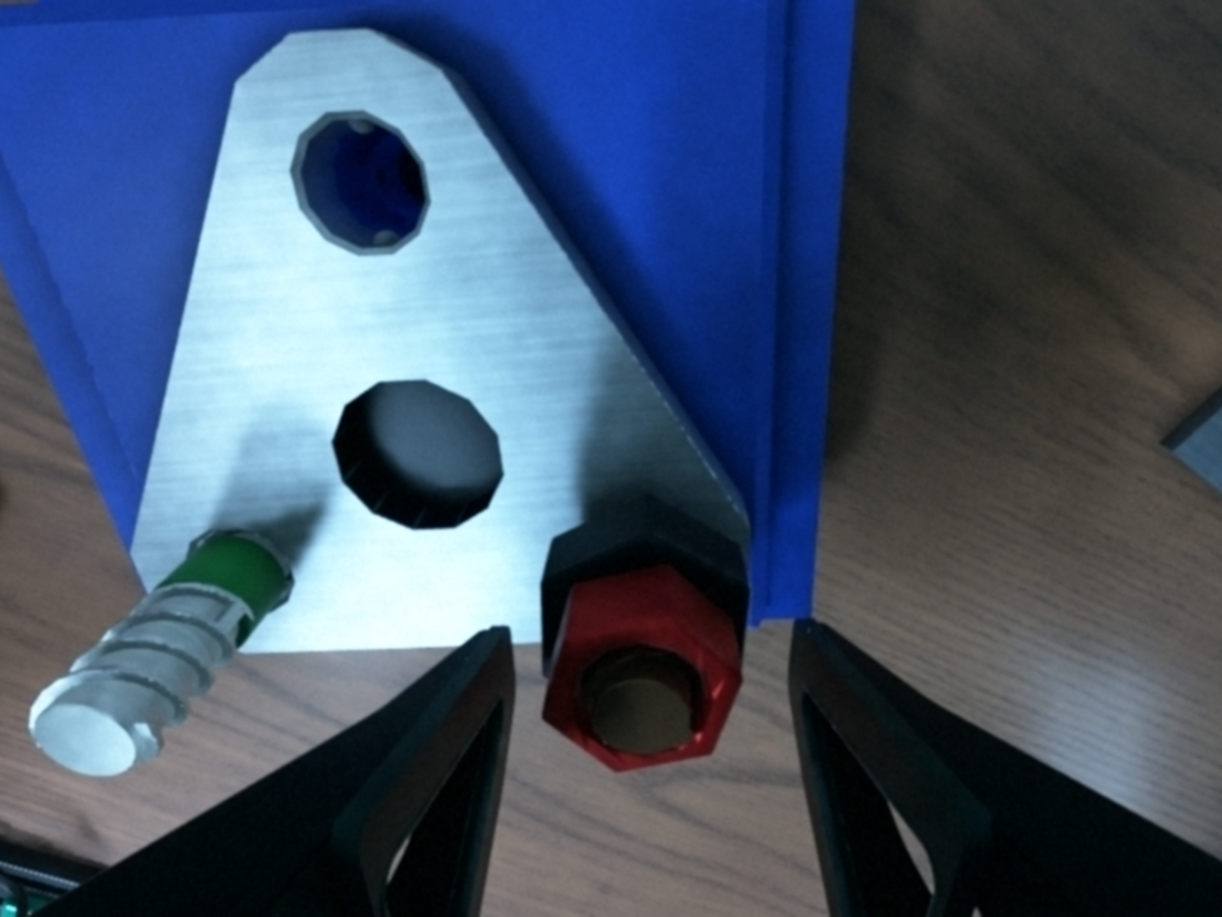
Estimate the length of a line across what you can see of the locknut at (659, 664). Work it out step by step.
Actual size ~ 3.2 cm
Edge pixels: (546, 686), (737, 650)
Apparent size = sqrt((737 - 546)**2 + (686 - 650)**2) = 194 px
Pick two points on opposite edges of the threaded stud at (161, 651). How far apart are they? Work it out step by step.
Actual size ~ 2.0 cm
Edge pixels: (127, 615), (201, 694)
Apparent size = sqrt((201 - 127)**2 + (694 - 615)**2) = 108 px
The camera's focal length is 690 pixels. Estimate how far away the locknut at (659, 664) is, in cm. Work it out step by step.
Distance from the camera = focal length * actual size / apparent size = 690 * 3.2 / 194 = 11.4 cm
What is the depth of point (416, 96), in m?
0.112
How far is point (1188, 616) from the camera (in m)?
0.248
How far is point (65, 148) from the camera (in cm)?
12.9
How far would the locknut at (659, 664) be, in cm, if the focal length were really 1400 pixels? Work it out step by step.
Distance from the camera = focal length * actual size / apparent size = 1400 * 3.2 / 194 = 23.1 cm
